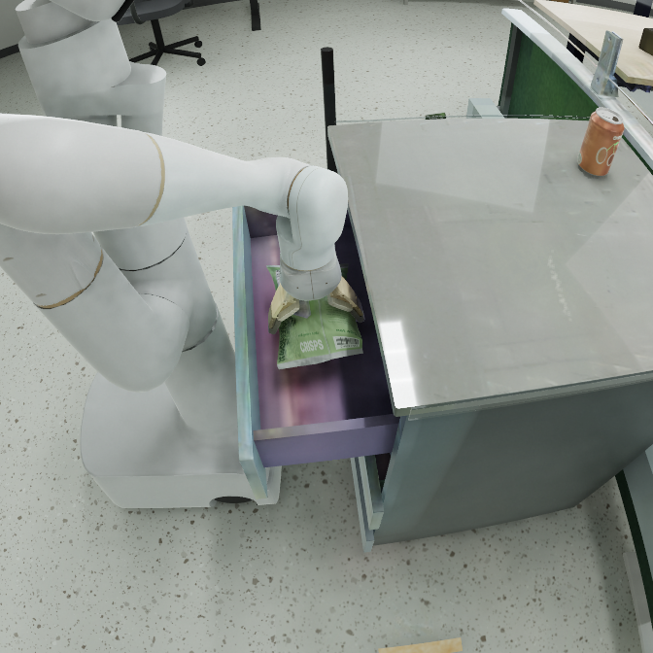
1. Report the depth value at the point at x=2, y=136.
[A] 21in
[B] 13in
[B]
2. Report the depth value at the point at x=144, y=521.
[A] 53in
[B] 79in
[A]
3. Report the depth value at the point at x=399, y=274.
[A] 10in
[B] 28in
[C] 17in
[B]
4. Report the depth value at the point at x=200, y=387.
[A] 55in
[B] 39in
[C] 28in
[D] 77in
[B]
